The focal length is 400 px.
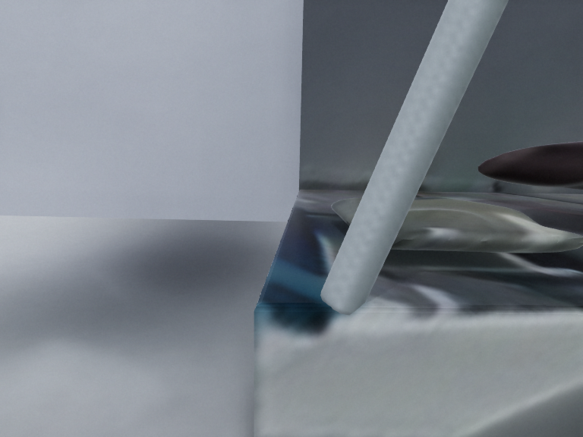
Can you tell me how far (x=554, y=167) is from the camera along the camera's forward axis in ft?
0.648

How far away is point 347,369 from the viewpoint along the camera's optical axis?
0.127m

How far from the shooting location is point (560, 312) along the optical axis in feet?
0.407

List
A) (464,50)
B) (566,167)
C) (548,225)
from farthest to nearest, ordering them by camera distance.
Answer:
(548,225)
(566,167)
(464,50)

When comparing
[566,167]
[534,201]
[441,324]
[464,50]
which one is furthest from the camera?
[534,201]

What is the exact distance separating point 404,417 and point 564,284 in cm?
7.4

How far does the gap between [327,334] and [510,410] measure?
0.066 meters

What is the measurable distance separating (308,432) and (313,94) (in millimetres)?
280

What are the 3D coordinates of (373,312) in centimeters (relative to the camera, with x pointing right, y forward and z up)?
(2.5, 12.3, -2.8)

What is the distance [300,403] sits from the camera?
0.129 m

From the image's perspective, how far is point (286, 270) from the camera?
0.499 ft

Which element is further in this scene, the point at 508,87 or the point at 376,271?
the point at 508,87

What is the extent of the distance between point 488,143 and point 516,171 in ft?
0.533

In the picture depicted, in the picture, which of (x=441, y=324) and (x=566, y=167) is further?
(x=566, y=167)

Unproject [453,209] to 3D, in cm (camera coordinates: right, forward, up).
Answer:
(6.9, 17.2, 0.4)

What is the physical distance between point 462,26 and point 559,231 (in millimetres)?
88

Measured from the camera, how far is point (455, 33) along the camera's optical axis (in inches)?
3.97

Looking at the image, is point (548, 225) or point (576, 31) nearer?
point (548, 225)

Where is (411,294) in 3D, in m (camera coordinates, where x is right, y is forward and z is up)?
(0.039, 0.132, -0.025)

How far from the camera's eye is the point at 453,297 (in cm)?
13.0

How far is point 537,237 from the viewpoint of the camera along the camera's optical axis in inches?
5.63

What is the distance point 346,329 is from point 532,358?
60 millimetres

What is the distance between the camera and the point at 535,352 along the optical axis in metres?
0.127
